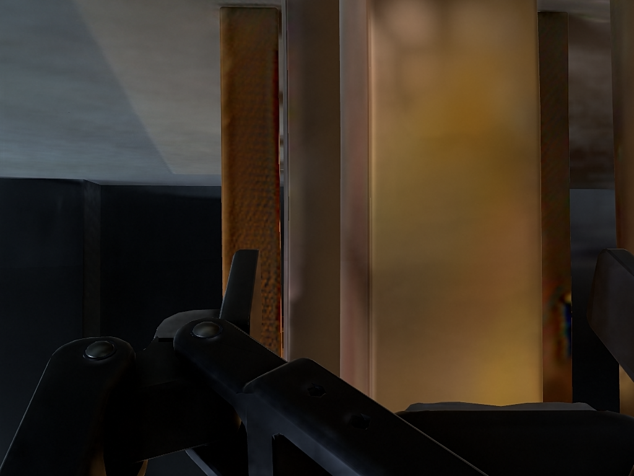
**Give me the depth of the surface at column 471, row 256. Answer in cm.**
Looks like 14.5 cm.

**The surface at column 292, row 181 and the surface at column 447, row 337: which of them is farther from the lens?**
The surface at column 292, row 181 is further away.

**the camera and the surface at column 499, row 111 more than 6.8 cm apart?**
Yes.

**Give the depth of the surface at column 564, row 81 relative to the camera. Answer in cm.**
Close to 53.0 cm.

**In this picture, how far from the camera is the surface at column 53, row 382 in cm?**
I'd say 9.9 cm.

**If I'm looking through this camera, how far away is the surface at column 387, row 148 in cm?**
Its depth is about 14.3 cm.

